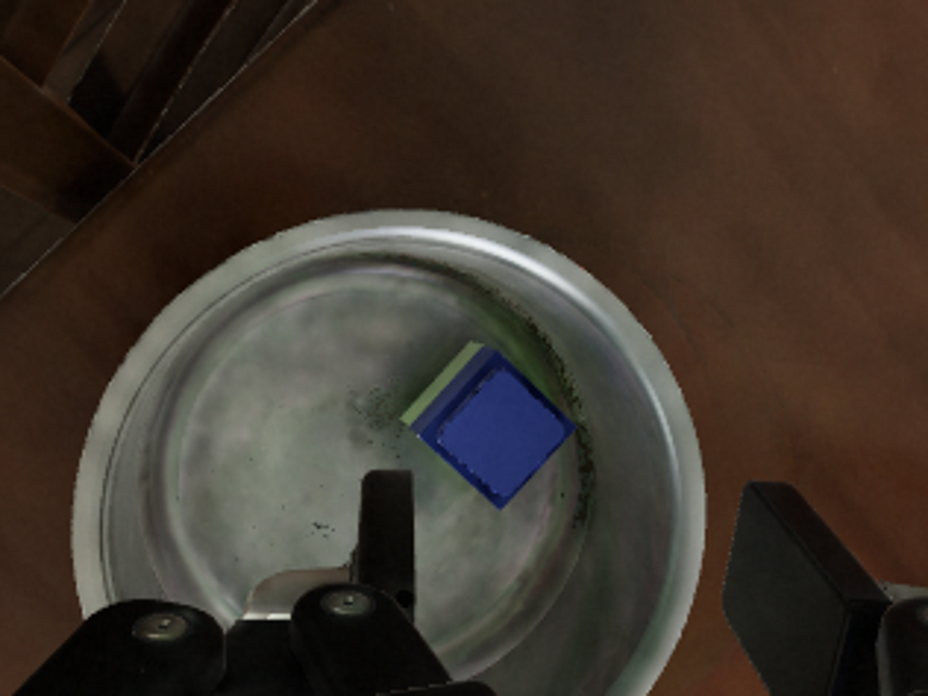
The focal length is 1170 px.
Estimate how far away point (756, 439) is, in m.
0.376
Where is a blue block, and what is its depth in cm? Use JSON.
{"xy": [497, 447], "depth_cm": 31.7}
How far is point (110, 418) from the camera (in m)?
0.270
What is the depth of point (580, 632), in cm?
33.5
